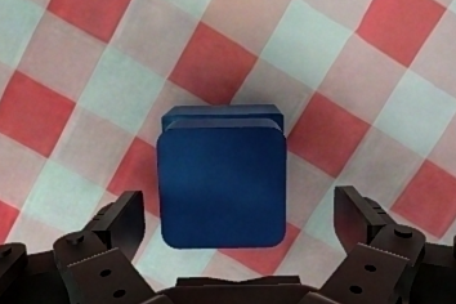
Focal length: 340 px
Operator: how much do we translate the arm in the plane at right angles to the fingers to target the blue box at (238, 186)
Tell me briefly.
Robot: The offset is 0.0 cm right and 0.6 cm up.
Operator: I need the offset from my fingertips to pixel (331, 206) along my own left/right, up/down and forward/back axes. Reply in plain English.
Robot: To get to pixel (331, 206): 6.1 cm right, 3.0 cm down and 6.4 cm forward.
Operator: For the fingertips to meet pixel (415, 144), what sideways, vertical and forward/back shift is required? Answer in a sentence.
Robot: 11.1 cm right, 1.1 cm up and 6.5 cm forward to get there.
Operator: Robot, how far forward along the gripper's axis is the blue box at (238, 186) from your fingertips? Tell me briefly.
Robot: Something like 0.6 cm.
